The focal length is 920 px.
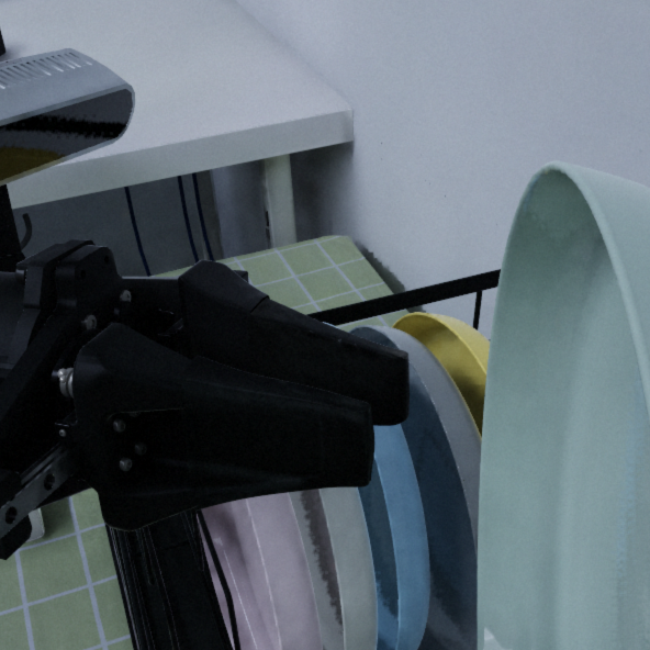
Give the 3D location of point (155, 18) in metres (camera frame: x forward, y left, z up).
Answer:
(1.199, 0.216, 0.388)

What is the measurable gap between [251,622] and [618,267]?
1.439ft

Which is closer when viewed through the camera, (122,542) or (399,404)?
(399,404)

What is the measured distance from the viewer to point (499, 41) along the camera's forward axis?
2.040 ft

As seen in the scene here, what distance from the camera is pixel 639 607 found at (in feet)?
0.52

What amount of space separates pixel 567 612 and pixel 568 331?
0.226 ft

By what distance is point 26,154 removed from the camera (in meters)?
0.25

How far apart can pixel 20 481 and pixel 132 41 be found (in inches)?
39.41

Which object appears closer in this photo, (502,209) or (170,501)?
(170,501)

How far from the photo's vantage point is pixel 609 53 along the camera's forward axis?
20.19 inches

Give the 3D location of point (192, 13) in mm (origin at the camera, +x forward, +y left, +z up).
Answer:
(1204, 169, 396)

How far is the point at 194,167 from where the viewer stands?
0.89 m

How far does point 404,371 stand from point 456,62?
0.48m

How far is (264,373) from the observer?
27.2 cm

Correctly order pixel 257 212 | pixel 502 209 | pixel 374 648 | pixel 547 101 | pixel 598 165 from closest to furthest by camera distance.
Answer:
pixel 374 648, pixel 598 165, pixel 547 101, pixel 502 209, pixel 257 212

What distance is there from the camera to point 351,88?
2.972 ft

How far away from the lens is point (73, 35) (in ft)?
3.81
